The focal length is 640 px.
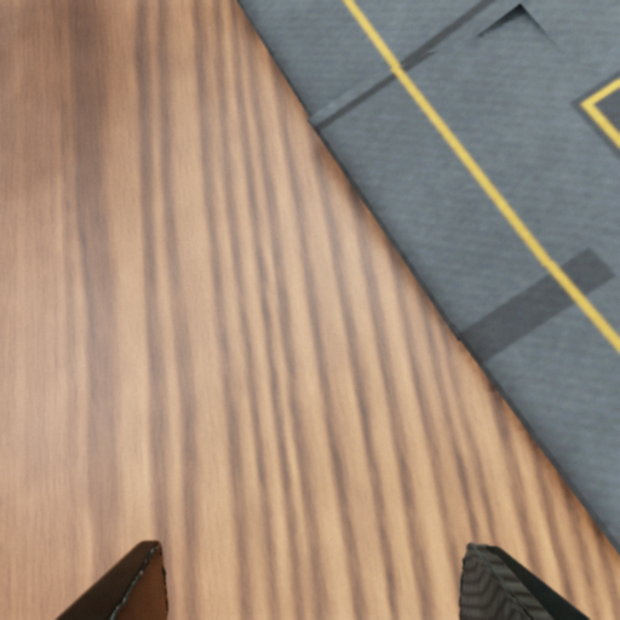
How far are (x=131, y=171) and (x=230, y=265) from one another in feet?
0.179

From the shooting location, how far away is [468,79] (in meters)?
0.183

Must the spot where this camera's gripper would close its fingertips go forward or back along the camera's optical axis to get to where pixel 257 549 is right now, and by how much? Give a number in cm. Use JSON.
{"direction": "forward", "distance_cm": 7.9}

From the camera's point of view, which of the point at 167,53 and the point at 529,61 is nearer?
the point at 529,61

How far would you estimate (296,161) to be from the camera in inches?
7.95

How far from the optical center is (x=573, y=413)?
0.153m

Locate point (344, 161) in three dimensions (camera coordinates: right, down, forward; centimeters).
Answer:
(1.0, -4.4, 18.7)

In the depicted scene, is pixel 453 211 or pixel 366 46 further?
pixel 366 46

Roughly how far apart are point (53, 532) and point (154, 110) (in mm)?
142

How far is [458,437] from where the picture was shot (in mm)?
163

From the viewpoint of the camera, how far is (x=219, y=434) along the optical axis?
0.181 metres

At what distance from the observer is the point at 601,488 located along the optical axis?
0.146 metres

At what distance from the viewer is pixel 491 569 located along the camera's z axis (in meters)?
0.078

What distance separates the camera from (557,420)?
0.153 m

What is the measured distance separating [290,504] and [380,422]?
0.033 meters

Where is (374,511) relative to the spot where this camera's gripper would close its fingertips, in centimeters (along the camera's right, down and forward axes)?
(1.5, 1.4, 7.4)

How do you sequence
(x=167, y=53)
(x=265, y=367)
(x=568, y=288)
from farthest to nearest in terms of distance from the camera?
(x=167, y=53)
(x=265, y=367)
(x=568, y=288)

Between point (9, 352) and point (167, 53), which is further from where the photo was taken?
point (167, 53)

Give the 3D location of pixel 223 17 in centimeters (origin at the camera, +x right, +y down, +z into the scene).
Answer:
(-3.1, -10.5, 22.9)

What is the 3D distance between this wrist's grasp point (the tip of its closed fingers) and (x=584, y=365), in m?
0.096

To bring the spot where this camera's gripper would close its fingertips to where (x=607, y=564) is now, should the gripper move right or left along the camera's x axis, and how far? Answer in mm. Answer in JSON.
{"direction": "right", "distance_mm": 66}

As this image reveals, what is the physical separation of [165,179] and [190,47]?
0.053m

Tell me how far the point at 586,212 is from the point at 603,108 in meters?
0.030

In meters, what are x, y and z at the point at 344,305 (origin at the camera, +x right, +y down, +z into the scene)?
(0.010, -0.001, 0.183)

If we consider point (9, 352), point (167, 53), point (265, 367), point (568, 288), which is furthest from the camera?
point (167, 53)

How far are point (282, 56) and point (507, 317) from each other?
0.113 m

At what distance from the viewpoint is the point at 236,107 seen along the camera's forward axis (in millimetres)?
215
